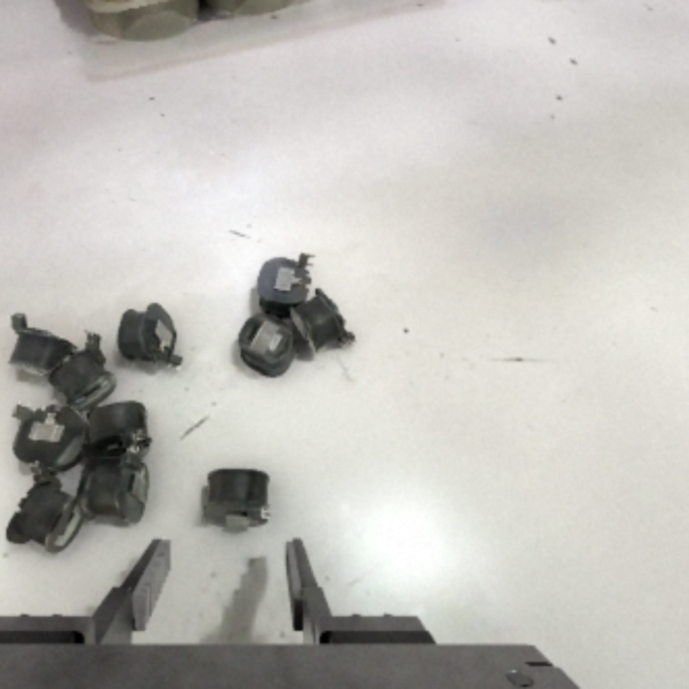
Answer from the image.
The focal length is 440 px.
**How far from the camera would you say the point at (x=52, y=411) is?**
about 204 mm

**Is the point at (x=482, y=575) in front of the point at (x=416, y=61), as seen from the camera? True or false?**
true

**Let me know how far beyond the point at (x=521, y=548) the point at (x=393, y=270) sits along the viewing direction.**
about 80 mm

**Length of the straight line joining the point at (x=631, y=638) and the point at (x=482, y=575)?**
about 70 mm

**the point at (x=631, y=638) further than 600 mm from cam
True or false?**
false

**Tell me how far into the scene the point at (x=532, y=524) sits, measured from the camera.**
about 248 mm

